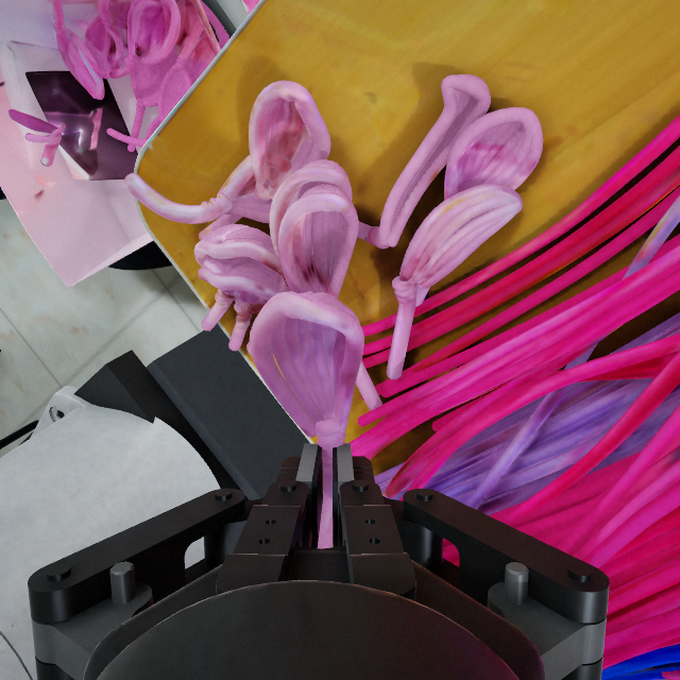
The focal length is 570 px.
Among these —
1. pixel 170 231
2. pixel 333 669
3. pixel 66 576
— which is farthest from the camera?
pixel 170 231

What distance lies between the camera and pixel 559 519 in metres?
0.229

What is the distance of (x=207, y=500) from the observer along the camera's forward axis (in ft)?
0.524

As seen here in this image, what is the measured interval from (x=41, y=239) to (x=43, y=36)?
23.0cm

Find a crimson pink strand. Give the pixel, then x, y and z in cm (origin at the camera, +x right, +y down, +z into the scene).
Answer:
[601, 221], at (10.9, -4.9, 23.8)

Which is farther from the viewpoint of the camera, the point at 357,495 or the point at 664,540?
the point at 664,540

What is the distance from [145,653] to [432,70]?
0.799 feet

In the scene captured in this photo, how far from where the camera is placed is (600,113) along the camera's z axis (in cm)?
22.9

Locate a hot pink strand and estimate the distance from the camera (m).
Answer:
(631,295), 0.212 m

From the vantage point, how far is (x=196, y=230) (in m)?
0.329

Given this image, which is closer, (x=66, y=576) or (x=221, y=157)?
(x=66, y=576)

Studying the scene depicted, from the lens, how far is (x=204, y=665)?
0.065m

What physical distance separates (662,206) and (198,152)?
225 mm

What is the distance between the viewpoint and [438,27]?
24.1cm

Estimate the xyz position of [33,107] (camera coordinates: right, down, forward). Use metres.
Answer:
(-0.345, -0.262, 0.646)

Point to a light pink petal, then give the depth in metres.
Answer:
(447, 228), 0.247 metres

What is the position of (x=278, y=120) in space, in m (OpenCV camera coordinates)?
(-0.028, -0.101, 0.265)

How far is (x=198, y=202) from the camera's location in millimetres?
321

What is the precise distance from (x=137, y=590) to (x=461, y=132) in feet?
0.677

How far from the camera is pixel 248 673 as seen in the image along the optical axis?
62 mm
